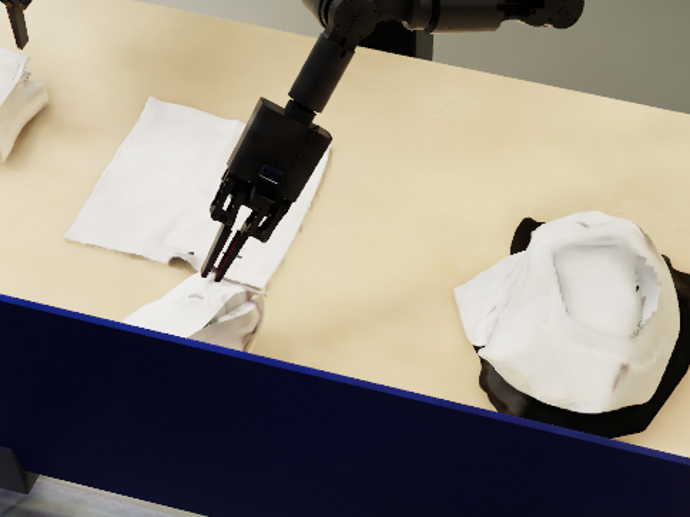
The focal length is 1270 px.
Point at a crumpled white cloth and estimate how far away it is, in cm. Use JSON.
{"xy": [563, 298], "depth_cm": 166.0}
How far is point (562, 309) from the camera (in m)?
1.632
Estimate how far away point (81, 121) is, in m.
1.931
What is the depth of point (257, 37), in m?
2.090
